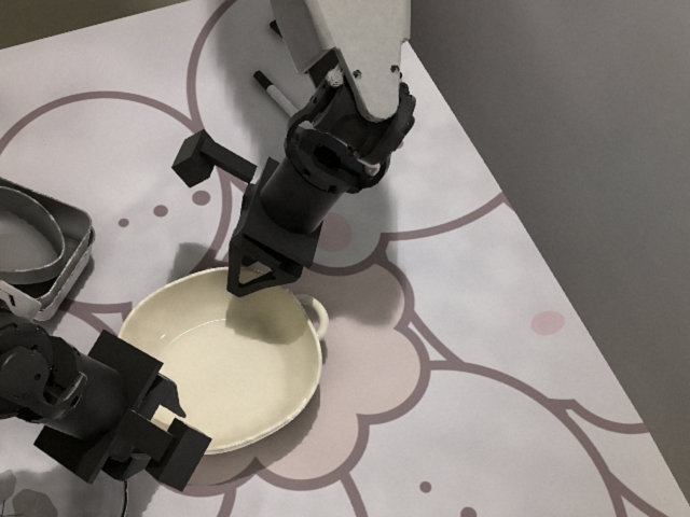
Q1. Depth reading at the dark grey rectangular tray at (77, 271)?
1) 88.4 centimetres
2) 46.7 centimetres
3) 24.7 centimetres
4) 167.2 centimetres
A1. 1

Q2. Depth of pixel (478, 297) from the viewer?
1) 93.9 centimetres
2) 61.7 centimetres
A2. 1

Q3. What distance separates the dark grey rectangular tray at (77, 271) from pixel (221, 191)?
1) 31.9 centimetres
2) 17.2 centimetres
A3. 2

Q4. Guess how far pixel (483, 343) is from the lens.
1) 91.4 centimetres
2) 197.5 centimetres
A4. 1

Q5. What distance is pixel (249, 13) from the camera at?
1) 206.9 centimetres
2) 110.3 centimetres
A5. 2

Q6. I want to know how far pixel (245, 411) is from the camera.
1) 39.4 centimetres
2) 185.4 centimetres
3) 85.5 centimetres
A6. 3

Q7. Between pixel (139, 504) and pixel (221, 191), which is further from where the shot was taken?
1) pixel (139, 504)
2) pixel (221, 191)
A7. 2

